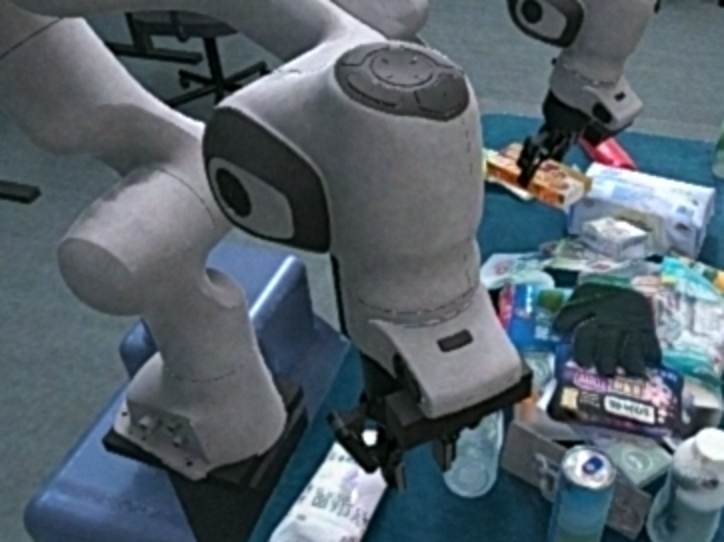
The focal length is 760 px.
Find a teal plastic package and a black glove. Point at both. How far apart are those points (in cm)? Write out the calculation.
Teal plastic package: pixel (707, 331), depth: about 102.2 cm
Black glove: pixel (609, 331), depth: about 96.4 cm
Difference across the image: about 14.6 cm
Depth difference = 102.2 - 96.4 = 5.8 cm
Total distance = sqrt(difference across the image^2 + depth difference^2) = sqrt(14.6^2 + 5.8^2) = 15.7 cm
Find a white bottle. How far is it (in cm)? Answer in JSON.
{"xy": [691, 499], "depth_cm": 78.0}
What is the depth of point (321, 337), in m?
1.355
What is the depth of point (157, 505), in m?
1.340
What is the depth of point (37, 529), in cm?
133.5
